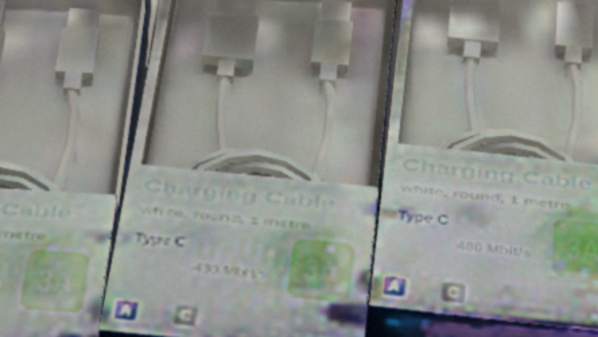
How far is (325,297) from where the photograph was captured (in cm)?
53.7

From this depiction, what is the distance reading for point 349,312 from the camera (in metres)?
0.534

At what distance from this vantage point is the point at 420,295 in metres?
0.538

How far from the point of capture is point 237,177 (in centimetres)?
56.0

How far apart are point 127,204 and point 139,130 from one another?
0.085 ft

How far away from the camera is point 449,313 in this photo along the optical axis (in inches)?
21.07

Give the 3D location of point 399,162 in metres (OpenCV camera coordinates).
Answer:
(0.028, -0.002, 0.564)

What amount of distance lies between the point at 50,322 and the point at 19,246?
0.087 feet

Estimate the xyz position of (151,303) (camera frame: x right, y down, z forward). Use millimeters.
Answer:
(-39, 36, 535)

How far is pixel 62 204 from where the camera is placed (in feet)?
1.814

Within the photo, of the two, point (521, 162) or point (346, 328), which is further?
point (521, 162)

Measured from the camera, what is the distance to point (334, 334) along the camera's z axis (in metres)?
0.530

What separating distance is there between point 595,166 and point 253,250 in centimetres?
10.1

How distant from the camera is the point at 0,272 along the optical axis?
0.539m

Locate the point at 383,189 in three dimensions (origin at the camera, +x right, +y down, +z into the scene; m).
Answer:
(0.023, 0.006, 0.559)

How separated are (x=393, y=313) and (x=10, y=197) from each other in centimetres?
11.1

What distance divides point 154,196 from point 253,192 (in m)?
0.028

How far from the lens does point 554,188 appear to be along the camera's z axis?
56.1 cm

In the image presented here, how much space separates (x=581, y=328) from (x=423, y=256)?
0.047 meters
